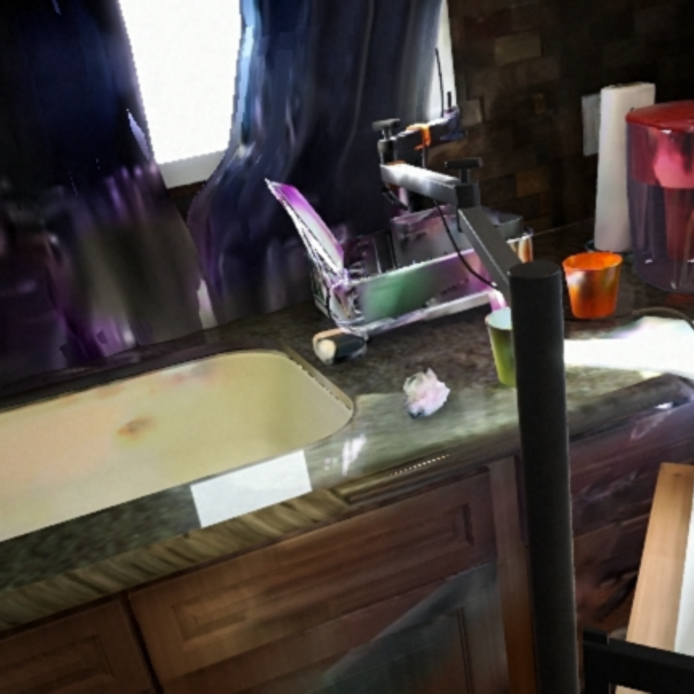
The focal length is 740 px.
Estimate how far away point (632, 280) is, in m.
1.208
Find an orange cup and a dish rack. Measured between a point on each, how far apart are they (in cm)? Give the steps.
Orange cup: pixel (604, 270), depth ~ 105.3 cm
Dish rack: pixel (410, 283), depth ~ 111.3 cm
Gap across the image ~ 27.1 cm
Depth gap = 111.3 - 105.3 = 6.0 cm
Distance = sqrt(gap across the image**2 + depth gap**2) = sqrt(27.1**2 + 6.0**2) = 27.8 cm
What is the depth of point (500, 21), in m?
1.340
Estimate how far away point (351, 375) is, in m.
1.063
